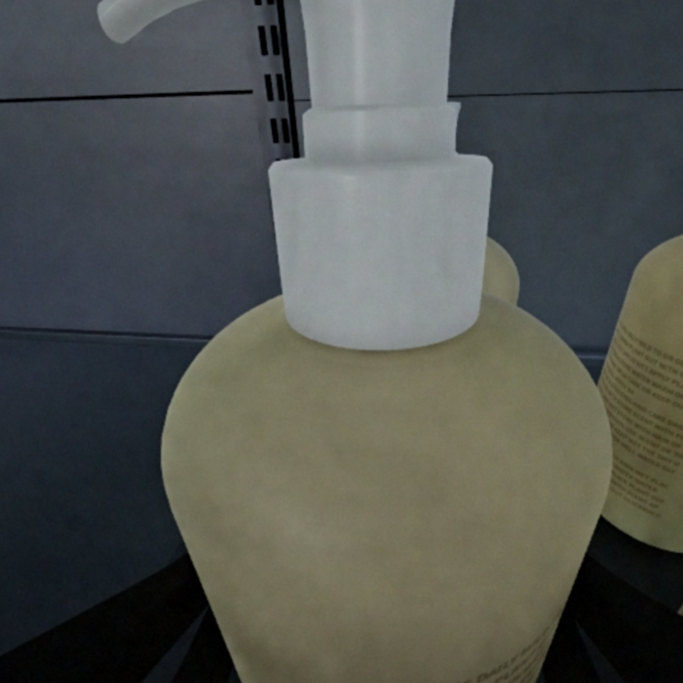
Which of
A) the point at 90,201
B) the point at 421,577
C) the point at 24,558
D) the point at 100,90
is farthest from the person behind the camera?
the point at 90,201

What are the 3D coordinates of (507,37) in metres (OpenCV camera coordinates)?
(0.101, -0.180, 0.239)

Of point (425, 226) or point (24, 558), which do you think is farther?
point (24, 558)

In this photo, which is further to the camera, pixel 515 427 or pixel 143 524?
pixel 143 524

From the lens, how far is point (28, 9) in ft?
0.949

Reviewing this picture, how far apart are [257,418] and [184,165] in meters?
0.318

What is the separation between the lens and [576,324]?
0.305 m

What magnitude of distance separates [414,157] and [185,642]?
7.07 inches

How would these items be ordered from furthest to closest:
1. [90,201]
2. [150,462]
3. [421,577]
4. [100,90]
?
[90,201] → [100,90] → [150,462] → [421,577]

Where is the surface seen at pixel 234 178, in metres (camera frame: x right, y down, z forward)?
(-0.077, -0.120, 0.310)

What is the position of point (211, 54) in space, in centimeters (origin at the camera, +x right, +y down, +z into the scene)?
(-8.2, -18.5, 27.8)

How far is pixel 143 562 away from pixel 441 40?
21.1 cm

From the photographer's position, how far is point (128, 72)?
293 mm

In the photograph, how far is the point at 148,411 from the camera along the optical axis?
278mm

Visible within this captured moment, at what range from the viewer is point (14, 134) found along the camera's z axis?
12.98 inches

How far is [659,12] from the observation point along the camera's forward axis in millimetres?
218

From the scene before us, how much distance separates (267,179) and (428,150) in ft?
0.928

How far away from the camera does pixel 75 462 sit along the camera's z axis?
0.239 metres

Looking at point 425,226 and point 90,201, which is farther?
point 90,201

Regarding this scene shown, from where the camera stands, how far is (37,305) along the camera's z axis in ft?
1.315

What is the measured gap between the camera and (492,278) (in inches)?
5.00
